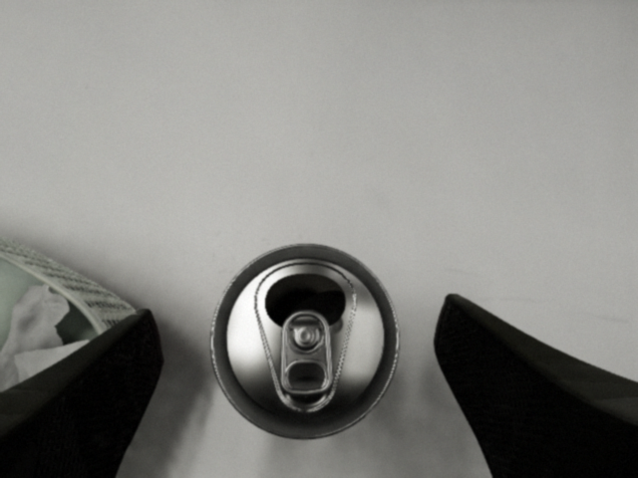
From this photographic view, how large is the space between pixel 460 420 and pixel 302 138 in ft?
0.738

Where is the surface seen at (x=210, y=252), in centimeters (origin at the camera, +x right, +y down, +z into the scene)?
(-7.6, 0.9, 25.5)

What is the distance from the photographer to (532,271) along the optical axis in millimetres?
260

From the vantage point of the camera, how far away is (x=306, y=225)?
0.858 ft

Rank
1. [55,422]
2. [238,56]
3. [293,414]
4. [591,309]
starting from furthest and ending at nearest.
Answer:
[238,56]
[591,309]
[293,414]
[55,422]

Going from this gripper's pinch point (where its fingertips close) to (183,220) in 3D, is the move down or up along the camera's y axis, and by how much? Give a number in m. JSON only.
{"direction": "up", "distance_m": 0.041}

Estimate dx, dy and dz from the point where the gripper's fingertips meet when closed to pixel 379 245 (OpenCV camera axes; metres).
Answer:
(0.049, -0.024, 0.141)

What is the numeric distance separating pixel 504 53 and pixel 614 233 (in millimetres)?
166

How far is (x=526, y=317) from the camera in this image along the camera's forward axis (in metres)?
0.253

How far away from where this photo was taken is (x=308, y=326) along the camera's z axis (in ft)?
0.349

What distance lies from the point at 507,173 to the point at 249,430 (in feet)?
0.848

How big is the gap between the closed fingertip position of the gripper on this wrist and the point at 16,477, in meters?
0.075

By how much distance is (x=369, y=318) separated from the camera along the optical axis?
0.109m

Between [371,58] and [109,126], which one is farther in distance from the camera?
[371,58]

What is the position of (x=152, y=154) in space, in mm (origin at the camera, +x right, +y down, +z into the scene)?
(-124, -63, 269)

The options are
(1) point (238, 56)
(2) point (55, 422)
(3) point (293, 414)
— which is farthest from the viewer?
(1) point (238, 56)

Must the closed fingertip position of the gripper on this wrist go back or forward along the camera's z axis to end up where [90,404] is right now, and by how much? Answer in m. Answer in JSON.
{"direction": "back", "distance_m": 0.038}

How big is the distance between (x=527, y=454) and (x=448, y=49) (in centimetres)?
30.6

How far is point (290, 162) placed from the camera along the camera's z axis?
0.891ft

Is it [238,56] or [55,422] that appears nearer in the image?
[55,422]

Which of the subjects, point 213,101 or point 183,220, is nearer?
point 183,220

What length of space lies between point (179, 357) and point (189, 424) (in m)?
0.042

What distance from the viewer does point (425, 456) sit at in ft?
0.759

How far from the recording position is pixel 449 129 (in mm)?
282

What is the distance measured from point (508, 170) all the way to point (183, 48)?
0.272 m

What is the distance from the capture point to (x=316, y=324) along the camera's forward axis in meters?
0.107

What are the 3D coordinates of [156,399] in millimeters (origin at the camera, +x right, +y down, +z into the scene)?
(-105, 104, 233)
